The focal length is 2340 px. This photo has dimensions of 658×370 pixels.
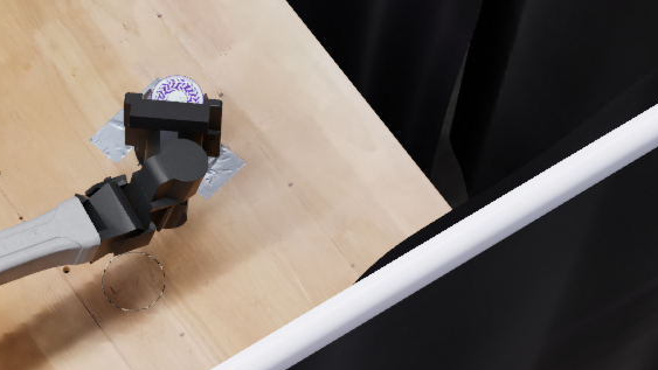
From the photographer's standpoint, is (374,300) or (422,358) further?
(422,358)

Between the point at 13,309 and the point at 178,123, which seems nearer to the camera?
the point at 178,123

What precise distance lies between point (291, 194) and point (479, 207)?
130.8 cm

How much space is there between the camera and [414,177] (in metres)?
2.98

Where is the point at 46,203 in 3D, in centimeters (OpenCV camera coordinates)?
(-35.7, 2.4, 294.9)

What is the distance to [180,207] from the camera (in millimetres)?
2692

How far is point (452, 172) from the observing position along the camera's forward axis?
3925mm

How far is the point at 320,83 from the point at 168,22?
215mm

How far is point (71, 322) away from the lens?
9.484 ft

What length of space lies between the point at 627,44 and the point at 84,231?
28.63 inches

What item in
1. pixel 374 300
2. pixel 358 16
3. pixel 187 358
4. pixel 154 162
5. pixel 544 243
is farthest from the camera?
pixel 358 16

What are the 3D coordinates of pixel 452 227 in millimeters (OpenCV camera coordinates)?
(86, 29, 1612)

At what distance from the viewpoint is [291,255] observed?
2937 mm

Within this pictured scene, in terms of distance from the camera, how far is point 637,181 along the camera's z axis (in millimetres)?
1924

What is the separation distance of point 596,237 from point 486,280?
0.19 m

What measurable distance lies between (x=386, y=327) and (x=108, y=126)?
1.25 m

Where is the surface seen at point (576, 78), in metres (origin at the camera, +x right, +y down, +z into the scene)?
(0.331, -0.142, 3.113)

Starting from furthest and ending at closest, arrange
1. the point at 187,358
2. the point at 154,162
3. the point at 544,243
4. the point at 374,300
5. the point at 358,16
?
1. the point at 358,16
2. the point at 187,358
3. the point at 154,162
4. the point at 544,243
5. the point at 374,300

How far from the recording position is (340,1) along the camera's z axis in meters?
3.70

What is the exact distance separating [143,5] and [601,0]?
0.60m

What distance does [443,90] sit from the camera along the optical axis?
3.42 metres

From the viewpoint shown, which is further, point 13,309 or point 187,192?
point 13,309

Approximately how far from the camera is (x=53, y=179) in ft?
9.72
